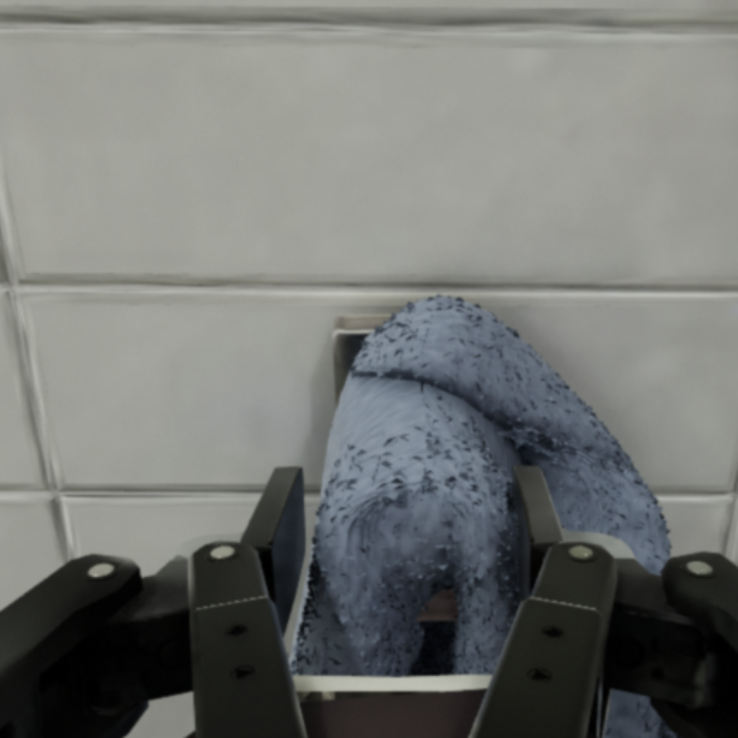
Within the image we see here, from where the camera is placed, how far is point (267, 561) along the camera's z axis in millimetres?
146

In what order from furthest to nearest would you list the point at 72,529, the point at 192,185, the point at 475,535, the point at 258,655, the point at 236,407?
the point at 72,529 → the point at 236,407 → the point at 192,185 → the point at 475,535 → the point at 258,655

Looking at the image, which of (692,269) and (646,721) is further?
(692,269)

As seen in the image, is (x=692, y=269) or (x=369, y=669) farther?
(x=692, y=269)

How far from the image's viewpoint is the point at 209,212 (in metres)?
0.227

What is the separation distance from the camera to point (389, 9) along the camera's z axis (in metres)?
0.198

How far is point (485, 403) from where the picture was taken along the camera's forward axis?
0.200 meters

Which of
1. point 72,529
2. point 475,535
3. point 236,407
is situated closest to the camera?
point 475,535

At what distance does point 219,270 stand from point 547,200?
0.099 metres

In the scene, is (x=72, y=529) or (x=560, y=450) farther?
(x=72, y=529)

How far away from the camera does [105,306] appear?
0.242 metres

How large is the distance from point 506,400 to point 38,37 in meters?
0.157

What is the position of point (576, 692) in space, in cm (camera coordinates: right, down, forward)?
(2.5, 3.9, 9.6)

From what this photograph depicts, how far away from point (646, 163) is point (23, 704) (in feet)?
0.620

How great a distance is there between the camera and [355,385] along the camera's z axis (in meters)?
0.204

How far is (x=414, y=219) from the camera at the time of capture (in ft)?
0.733

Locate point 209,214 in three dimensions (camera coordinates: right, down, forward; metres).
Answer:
(-0.046, -0.045, 0.227)

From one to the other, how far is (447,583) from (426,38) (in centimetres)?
13.7

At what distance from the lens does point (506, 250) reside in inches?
8.89

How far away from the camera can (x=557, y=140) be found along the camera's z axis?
21.0cm

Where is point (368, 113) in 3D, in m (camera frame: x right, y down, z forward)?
(0.000, -0.070, 0.211)

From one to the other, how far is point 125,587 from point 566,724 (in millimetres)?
74

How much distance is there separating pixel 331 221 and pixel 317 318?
3.1 cm
